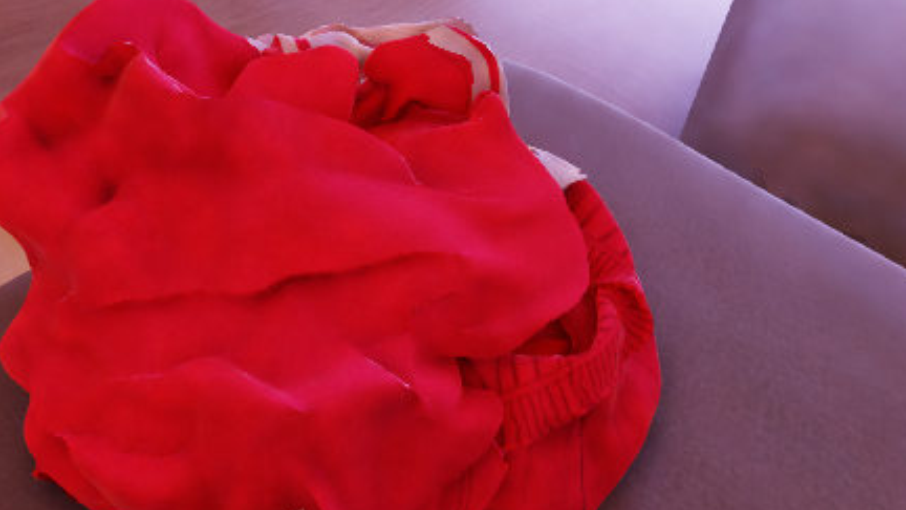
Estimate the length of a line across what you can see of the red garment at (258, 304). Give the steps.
Actual size ≈ 18.6 cm
Edge pixels: (42, 469), (509, 116)
Size in pixels = √((509 - 42)² + (469 - 116)²) = 585 px
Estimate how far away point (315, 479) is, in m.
0.13
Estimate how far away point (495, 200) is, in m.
0.19
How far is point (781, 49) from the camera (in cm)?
66.9
